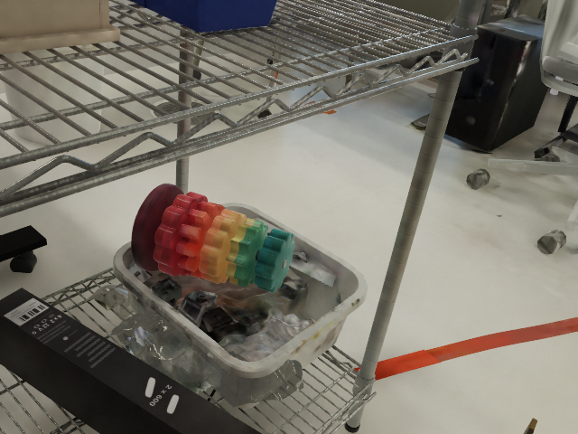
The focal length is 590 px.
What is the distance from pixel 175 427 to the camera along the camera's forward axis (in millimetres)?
744

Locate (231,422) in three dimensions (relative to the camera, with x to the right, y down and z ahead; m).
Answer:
(-0.074, 0.265, 0.760)

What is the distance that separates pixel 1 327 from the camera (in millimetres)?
881

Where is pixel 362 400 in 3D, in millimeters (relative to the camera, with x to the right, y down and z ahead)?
(129, 321, 1029)

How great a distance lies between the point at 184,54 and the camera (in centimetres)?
104.3

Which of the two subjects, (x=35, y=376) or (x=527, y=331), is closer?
(x=35, y=376)

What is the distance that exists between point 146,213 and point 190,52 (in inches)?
18.26

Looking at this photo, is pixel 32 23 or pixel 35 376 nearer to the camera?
pixel 32 23

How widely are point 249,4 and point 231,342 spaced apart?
495 mm

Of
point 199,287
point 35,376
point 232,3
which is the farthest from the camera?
point 199,287

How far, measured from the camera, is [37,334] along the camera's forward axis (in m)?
0.847

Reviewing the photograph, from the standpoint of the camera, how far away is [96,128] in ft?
6.321

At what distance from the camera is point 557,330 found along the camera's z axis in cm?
139.9

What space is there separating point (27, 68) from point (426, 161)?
4.420 ft

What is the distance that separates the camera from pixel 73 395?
2.784 ft

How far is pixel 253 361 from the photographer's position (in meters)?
0.838

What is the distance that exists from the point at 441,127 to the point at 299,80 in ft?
1.054

